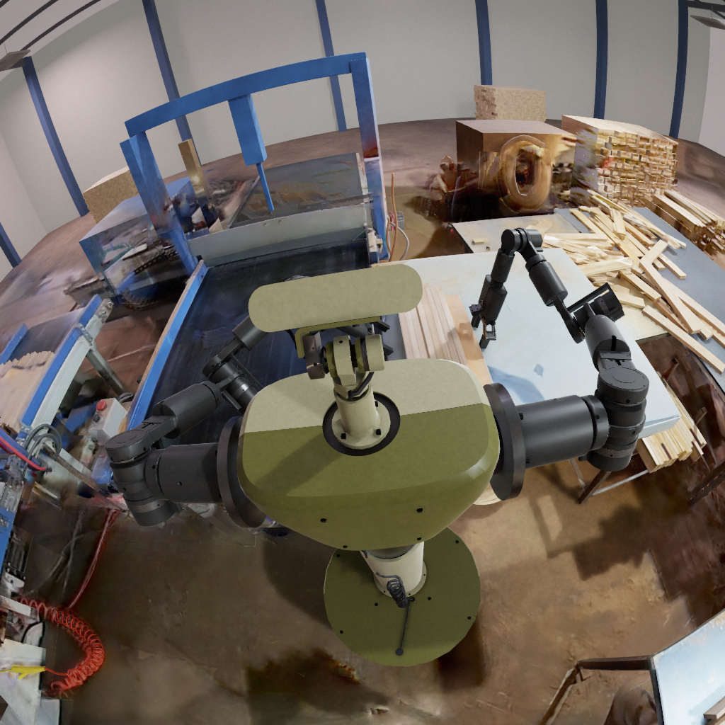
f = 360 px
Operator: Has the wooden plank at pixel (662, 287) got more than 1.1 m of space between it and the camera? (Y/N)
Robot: Y
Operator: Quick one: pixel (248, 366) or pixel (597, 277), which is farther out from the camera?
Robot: pixel (597, 277)
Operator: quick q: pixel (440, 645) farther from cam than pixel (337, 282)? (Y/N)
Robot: Y
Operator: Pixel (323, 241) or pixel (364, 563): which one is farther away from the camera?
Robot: pixel (323, 241)
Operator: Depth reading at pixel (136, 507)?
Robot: 0.479 m
